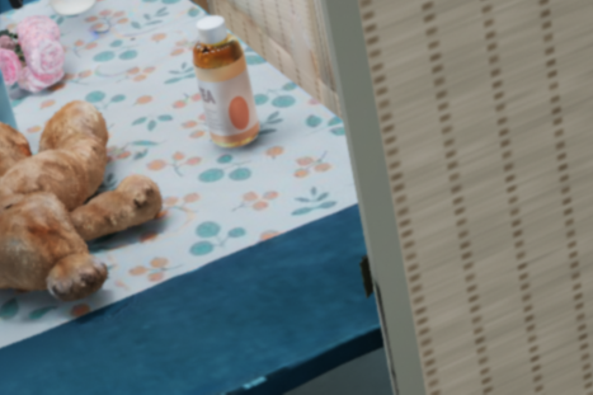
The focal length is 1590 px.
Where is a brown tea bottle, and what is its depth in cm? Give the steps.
Location: (227, 121)
Opposite edges: (200, 97), (251, 86)
Span in the image = sqrt((251 - 200)**2 + (97 - 86)**2) = 52 px
Physical span ~ 6.8 cm
Distance = focal length * physical span / span in the image = 1590 * 6.8 / 52 = 207.9 cm
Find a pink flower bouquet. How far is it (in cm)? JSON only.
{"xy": [34, 31], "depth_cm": 237.4}
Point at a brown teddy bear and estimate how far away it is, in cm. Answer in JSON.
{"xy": [51, 219], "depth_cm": 189.0}
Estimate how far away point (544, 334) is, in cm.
173.4
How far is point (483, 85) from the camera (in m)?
1.573
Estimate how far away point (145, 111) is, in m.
2.264
